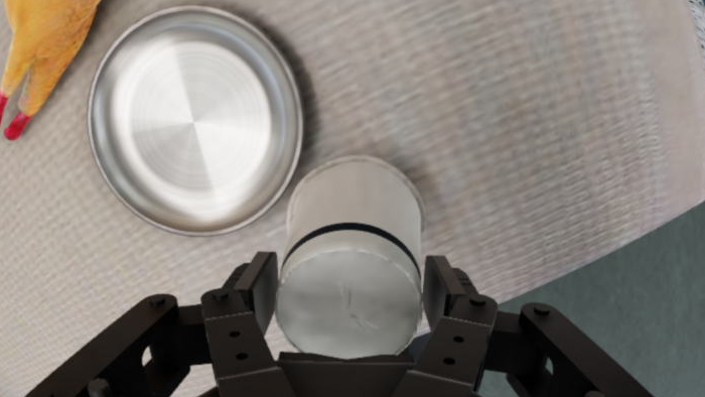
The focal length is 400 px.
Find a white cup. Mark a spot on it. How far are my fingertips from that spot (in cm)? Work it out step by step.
Where the fingertips would meet: pixel (350, 279), depth ≈ 15.6 cm
White cup: pixel (343, 224), depth ≈ 13.8 cm
Ahead = object depth - fingertip depth = 13.8 - 15.6 = -1.8 cm
Right of the fingertips ≈ -0.2 cm
Down from the fingertips ≈ -2.0 cm
Total distance = √(ahead² + right² + down²) = √((-1.8)² + (-0.2)² + (-2.0)²) = 2.7 cm
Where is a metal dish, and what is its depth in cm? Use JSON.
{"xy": [200, 114], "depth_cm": 21.7}
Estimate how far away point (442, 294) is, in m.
0.125
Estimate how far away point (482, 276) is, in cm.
27.7
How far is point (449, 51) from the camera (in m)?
0.205
